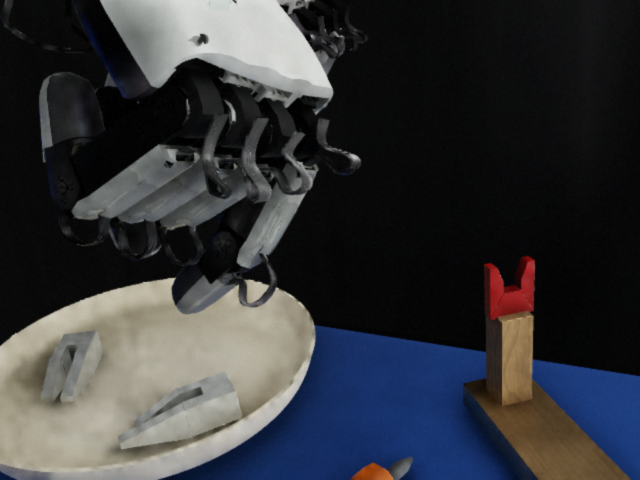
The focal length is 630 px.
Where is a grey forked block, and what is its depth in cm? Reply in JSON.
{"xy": [178, 415], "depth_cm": 31.4}
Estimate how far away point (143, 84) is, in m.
0.194
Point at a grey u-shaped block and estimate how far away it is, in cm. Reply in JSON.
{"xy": [77, 348], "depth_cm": 38.2}
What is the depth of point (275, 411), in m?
0.311
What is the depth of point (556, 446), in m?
0.272
